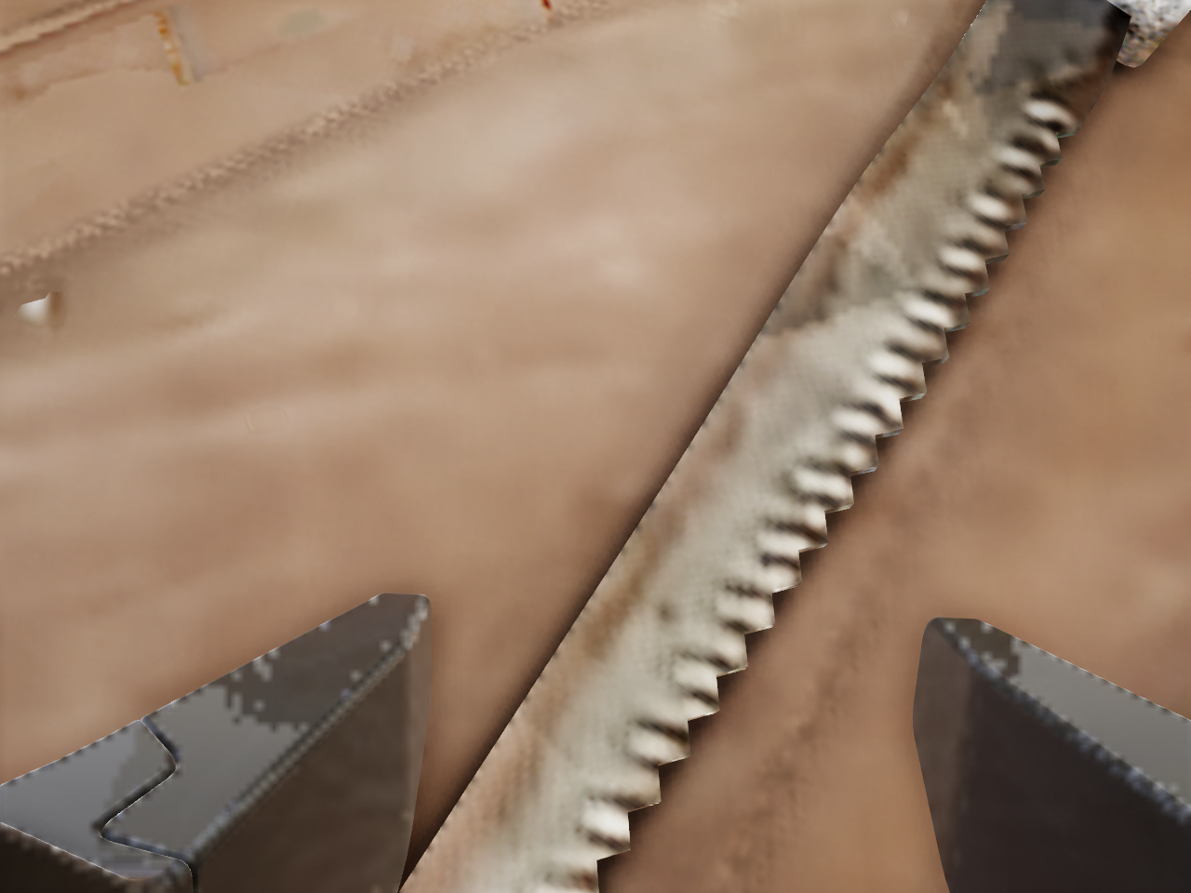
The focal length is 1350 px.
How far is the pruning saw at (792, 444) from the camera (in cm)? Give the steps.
Physical size ~ 1.7 cm
Edges: (720, 396), (851, 484)
Size in the image = sqrt((851 - 720)**2 + (484 - 396)**2) = 158 px
Depth = focal length * physical size / size in the image = 1350 * 1.7 / 158 = 14.5 cm
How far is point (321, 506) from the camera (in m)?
0.145
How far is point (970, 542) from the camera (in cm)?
15.5
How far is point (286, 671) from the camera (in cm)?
8.7
